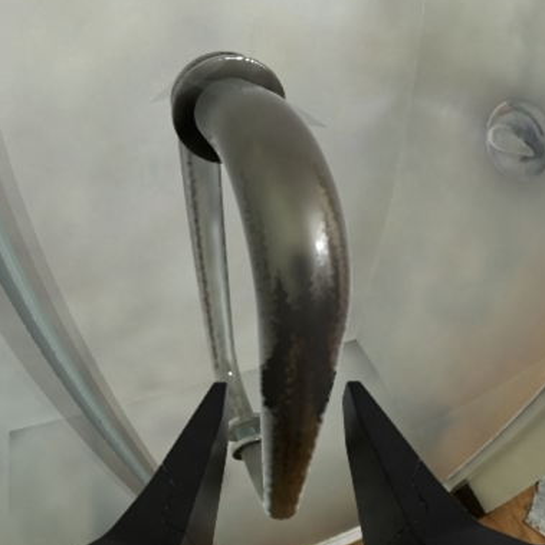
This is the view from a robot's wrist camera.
Camera-to-point 327,368 range?
A: 3.5 centimeters
B: 7.2 centimeters
B
distance from camera to point 386,465?
A: 1.0 centimeters
B: 3.7 centimeters
C: 1.9 centimeters
D: 7.2 centimeters
D
Depth of point 403,465 from the viewer?
A: 7.2 centimeters
B: 11.3 centimeters
A
So how far is point 174,99 from point 386,465?
A: 21.8 centimeters
B: 98.7 centimeters
C: 10.3 centimeters
D: 46.4 centimeters
C
Measure point 447,516 to point 430,482, straight line.
1.0 centimeters
